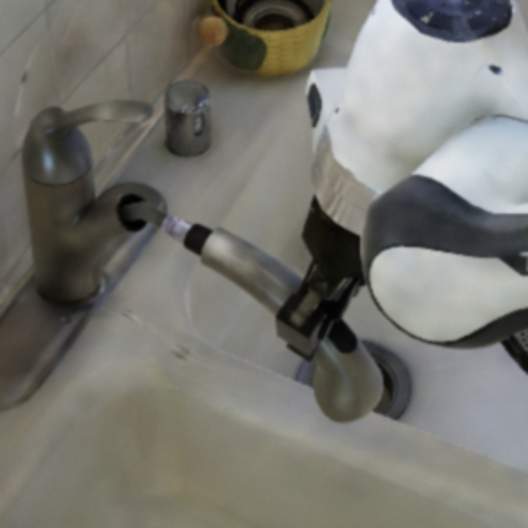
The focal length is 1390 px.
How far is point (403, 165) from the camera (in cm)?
83.3
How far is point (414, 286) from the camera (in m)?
0.729
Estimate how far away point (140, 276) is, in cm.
120.0
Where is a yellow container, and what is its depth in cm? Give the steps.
Location: (244, 45)
Edges: (210, 16), (330, 16)
Size in the image = 330 − 210 = 120 px
True size ≈ 11.8 cm
Depth = focal length × true size ÷ size in the image = 1390 × 11.8 ÷ 120 = 136.7 cm
